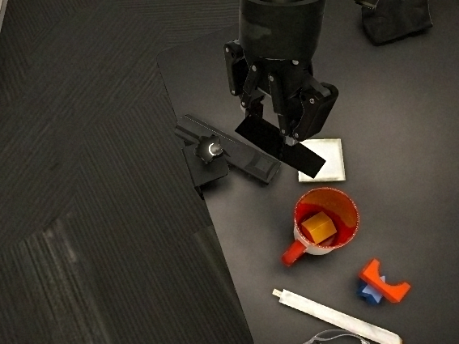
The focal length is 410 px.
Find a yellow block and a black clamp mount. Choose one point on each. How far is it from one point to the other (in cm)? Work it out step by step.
Yellow block: at (319, 225), depth ≈ 64.5 cm
Black clamp mount: at (201, 167), depth ≈ 70.5 cm
Gap in the image plane ≈ 20.8 cm
Depth gap = 70.5 - 64.5 = 6.0 cm
Total distance = √(gap in the image plane² + depth gap²) = √(20.8² + 6.0²) = 21.6 cm
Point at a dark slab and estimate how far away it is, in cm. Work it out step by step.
Position in the image: (260, 167)
Opposite edges: (177, 123), (276, 174)
Span in the image = √((276 - 177)² + (174 - 123)²) = 111 px
Real span ≈ 20.3 cm
Depth = focal length · real span / span in the image = 410 · 20.3 / 111 = 75.0 cm
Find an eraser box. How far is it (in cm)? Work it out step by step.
Position in the image: (254, 122)
Opposite edges: (255, 145), (269, 123)
Span in the image = √((269 - 255)² + (145 - 123)²) = 26 px
Real span ≈ 2.8 cm
Depth = focal length · real span / span in the image = 410 · 2.8 / 26 = 44.2 cm
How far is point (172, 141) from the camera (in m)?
1.72
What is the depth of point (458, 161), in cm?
69.2
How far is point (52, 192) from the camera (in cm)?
171.9
